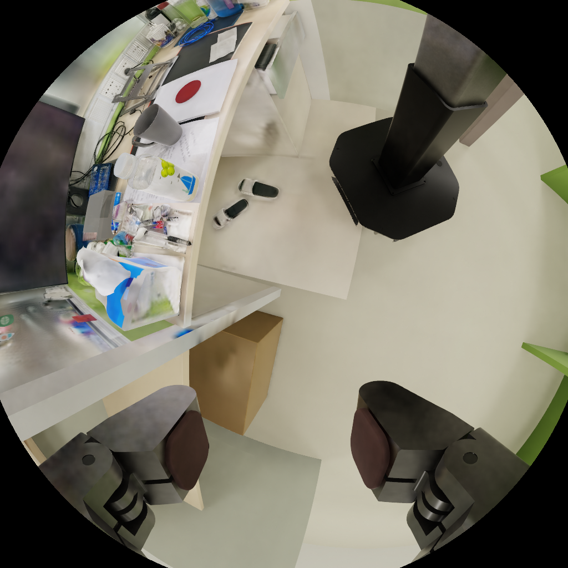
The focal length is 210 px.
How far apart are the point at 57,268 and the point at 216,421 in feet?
3.23

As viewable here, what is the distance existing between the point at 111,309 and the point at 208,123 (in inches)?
17.18

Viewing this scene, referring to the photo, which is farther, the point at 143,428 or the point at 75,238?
the point at 75,238

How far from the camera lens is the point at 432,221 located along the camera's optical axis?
67.3cm

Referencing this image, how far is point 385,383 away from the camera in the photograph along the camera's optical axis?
0.08 metres

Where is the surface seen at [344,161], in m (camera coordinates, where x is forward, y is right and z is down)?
(0.737, 0.248, -0.501)

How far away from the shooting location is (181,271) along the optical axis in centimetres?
40.5

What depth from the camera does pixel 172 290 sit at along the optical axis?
14.85 inches

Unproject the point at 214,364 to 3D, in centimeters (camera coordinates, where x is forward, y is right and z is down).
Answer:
(84.9, -30.3, 35.2)

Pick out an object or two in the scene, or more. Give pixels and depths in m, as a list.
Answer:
- drawer (289, 48): 0.403 m
- black desk mat (197, 61): 0.347 m
- clear water bottle (156, 178): 0.270 m
- red round coaster (187, 90): 0.360 m
- white paper sheet (165, 97): 0.383 m

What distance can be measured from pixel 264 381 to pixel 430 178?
50.00 inches

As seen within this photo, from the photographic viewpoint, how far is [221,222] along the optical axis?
3.679ft

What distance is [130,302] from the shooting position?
0.29m

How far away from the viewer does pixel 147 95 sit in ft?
1.28

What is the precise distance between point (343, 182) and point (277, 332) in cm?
77.6

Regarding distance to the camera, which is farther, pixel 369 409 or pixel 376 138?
pixel 376 138

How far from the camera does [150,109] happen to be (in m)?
0.29

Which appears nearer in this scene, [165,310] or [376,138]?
[165,310]
